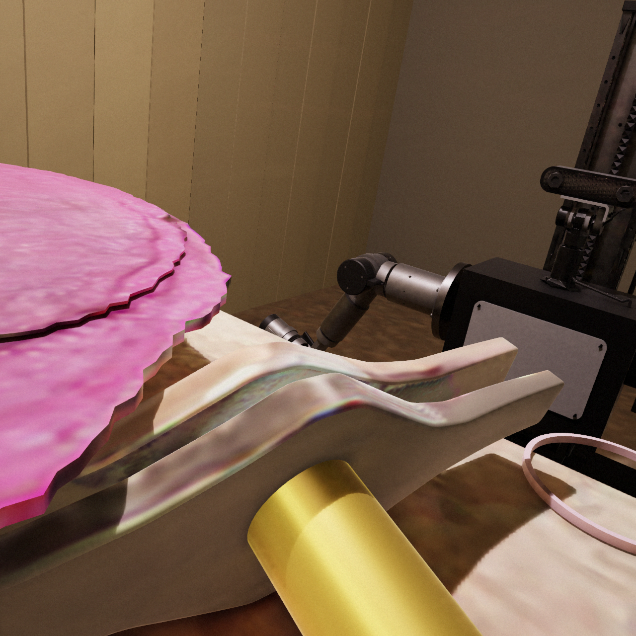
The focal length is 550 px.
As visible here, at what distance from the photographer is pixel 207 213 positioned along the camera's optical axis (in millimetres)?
2301

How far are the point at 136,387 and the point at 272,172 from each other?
251.6 centimetres

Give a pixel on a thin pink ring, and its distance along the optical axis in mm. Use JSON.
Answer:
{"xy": [592, 440], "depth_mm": 292}

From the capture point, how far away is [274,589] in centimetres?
17.2

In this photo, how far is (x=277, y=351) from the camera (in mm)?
159

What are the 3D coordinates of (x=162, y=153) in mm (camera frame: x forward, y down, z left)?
(2017, -603, 570)

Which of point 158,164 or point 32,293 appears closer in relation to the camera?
point 32,293

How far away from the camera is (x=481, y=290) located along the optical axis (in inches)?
37.07

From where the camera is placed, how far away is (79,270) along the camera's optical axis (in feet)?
0.628

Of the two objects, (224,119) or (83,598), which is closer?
(83,598)

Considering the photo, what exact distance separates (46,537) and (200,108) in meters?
2.191

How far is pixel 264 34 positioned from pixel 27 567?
2.439m

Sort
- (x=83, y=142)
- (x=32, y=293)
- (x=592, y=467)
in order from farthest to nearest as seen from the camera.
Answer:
(x=83, y=142) > (x=592, y=467) > (x=32, y=293)

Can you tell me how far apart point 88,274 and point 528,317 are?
828 millimetres

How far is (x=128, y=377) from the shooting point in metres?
0.134

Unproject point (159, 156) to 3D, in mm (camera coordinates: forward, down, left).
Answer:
(2013, -589, 578)

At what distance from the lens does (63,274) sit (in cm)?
18.5

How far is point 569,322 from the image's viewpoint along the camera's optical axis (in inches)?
34.25
